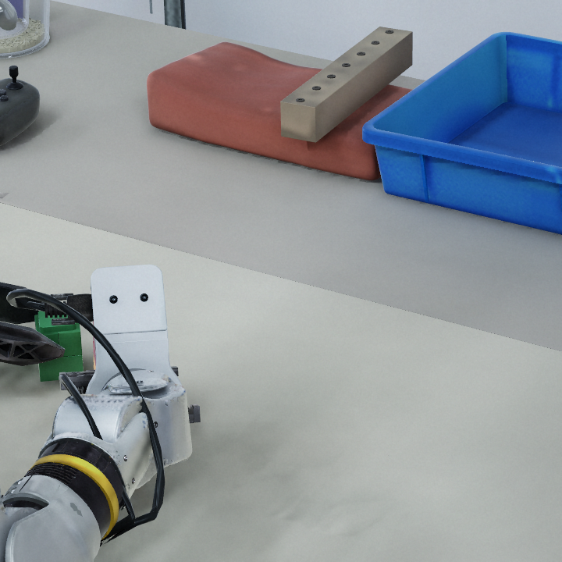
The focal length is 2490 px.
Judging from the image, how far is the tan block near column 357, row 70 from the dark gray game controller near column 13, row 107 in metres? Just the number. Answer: 0.3
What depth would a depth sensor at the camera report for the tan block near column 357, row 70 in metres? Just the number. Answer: 2.1
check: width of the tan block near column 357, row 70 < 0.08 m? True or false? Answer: true
